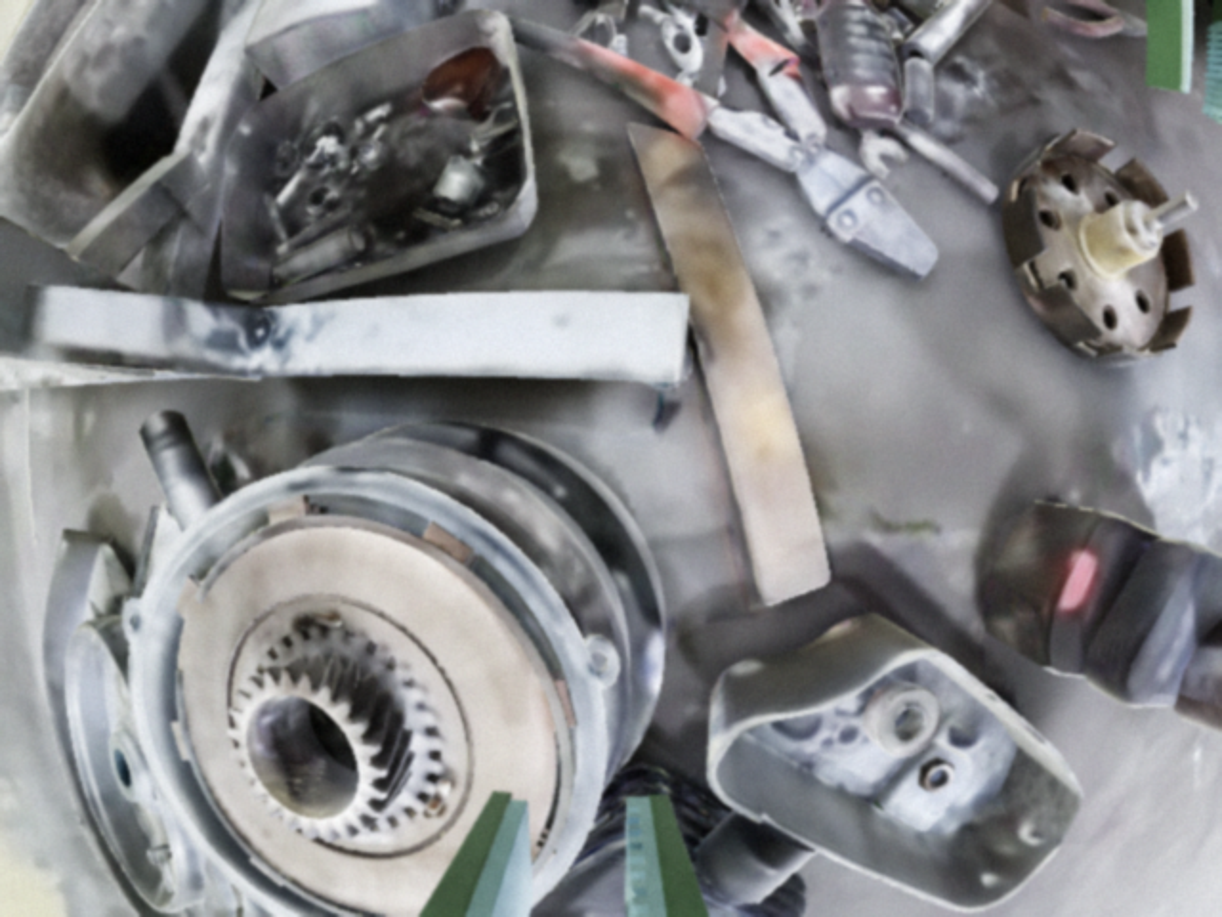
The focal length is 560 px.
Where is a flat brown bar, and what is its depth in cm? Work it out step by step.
Pixel: (695, 203)
Endpoints: (700, 363), (771, 343)
Apparent size = √((771 − 700)² + (363 − 343)²) = 74 px
True size ≈ 3.1 cm
Depth = focal length × true size ÷ apparent size = 560 × 3.1 ÷ 74 = 23.5 cm
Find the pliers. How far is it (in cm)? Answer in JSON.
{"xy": [823, 191], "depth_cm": 22.3}
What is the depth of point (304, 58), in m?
0.227
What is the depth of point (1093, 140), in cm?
18.7
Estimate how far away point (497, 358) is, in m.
0.195
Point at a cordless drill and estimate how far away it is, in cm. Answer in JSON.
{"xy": [1051, 597], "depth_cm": 17.4}
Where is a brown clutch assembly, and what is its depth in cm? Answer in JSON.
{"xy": [1104, 247], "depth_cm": 18.8}
